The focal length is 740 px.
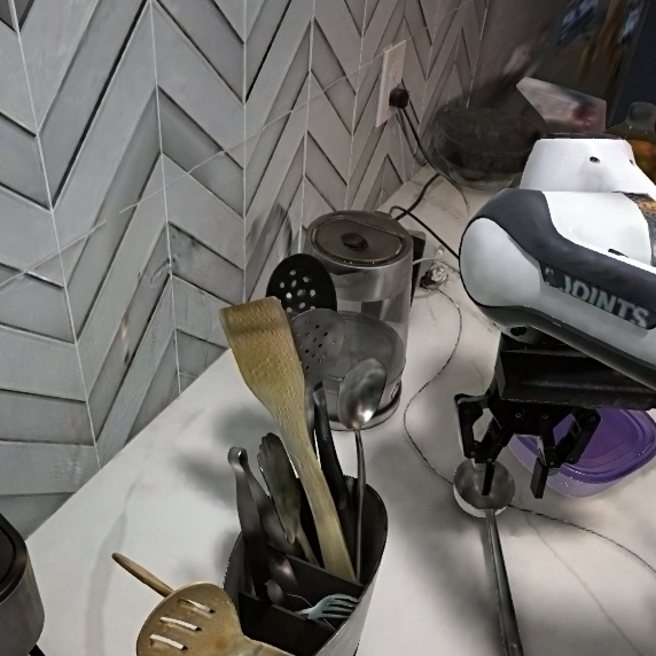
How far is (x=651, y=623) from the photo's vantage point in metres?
0.75

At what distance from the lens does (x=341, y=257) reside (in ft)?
2.66

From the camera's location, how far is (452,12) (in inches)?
53.94

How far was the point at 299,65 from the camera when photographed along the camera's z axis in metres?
0.94

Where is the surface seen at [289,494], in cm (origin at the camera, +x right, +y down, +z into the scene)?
(-3.4, 14.9, 66.1)

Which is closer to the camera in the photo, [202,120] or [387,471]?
[202,120]

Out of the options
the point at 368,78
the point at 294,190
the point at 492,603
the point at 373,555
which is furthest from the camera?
the point at 368,78

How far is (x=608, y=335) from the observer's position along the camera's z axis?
16.98 inches

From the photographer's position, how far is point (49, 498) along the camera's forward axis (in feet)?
2.60

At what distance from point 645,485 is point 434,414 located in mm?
268

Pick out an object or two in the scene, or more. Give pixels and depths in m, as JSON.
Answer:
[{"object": "wooden spatula", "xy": [266, 350], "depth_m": 0.624}, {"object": "dark rounded container", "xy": [486, 153], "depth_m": 1.365}, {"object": "metal utensil", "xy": [357, 404], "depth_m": 0.695}, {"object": "slotted wooden spoon", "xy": [215, 648], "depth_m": 0.483}]

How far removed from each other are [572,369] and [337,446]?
375mm

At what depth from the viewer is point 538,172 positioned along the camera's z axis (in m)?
0.61

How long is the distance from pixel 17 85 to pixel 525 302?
16.16 inches

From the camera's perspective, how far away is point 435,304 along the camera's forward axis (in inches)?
45.62

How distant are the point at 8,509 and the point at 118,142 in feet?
1.23

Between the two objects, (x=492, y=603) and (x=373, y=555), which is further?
(x=492, y=603)

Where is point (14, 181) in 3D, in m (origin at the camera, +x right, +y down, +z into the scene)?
(-0.252, -0.117, 0.603)
